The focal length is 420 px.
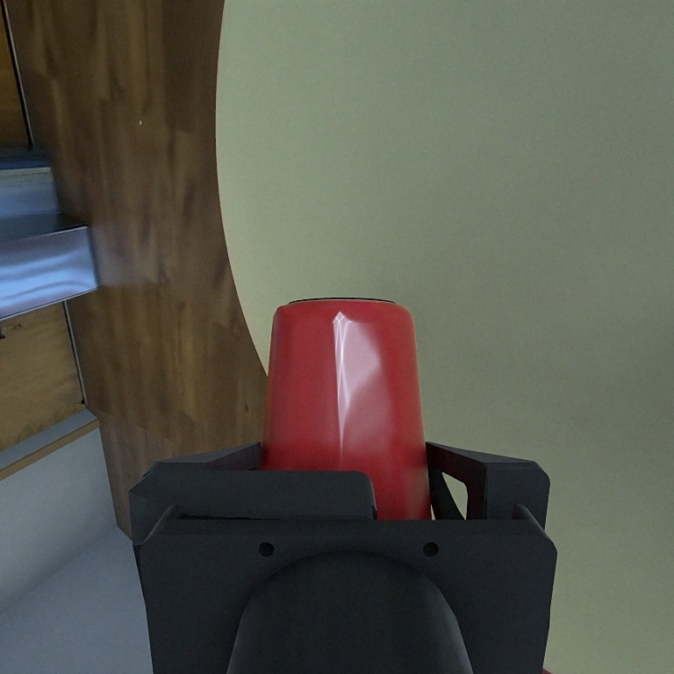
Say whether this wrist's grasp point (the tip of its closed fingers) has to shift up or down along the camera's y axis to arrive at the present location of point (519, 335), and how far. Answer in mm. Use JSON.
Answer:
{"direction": "up", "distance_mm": 59}

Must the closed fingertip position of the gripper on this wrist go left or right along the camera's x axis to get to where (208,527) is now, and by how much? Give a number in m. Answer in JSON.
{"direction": "left", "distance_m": 0.035}

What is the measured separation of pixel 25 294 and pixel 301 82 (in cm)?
184.5

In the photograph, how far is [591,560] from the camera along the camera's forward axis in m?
0.247

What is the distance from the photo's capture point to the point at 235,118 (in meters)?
0.272

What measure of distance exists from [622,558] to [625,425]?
88mm

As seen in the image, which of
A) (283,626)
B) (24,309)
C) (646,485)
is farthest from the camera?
(24,309)

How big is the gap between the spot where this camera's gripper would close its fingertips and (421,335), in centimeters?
9.0

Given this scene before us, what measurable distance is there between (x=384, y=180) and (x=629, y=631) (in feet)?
0.997

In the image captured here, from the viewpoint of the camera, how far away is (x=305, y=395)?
0.163 m

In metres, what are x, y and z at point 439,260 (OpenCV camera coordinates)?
(0.056, -0.042, 0.230)

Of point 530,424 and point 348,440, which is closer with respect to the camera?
point 348,440

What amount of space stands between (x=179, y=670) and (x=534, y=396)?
19.9 cm

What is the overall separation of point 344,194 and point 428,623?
0.710 ft

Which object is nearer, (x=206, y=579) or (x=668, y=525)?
(x=206, y=579)

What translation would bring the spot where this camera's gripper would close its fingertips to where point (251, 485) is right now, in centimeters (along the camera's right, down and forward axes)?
(-2.8, -1.4, -8.5)

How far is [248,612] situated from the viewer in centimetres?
10.0

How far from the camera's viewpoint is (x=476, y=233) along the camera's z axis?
214 millimetres

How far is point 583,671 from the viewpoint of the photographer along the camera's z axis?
28.3cm

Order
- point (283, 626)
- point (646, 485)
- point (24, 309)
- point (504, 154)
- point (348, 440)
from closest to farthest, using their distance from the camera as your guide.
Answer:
1. point (283, 626)
2. point (348, 440)
3. point (504, 154)
4. point (646, 485)
5. point (24, 309)

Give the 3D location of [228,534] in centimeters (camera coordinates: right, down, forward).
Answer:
(-2.6, 4.8, 10.1)

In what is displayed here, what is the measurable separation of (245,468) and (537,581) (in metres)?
0.113

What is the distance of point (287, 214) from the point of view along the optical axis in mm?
277

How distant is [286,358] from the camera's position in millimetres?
171

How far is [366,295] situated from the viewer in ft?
0.874

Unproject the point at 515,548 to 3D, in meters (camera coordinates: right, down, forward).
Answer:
(0.043, 0.051, 0.101)

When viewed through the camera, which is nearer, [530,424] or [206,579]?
[206,579]
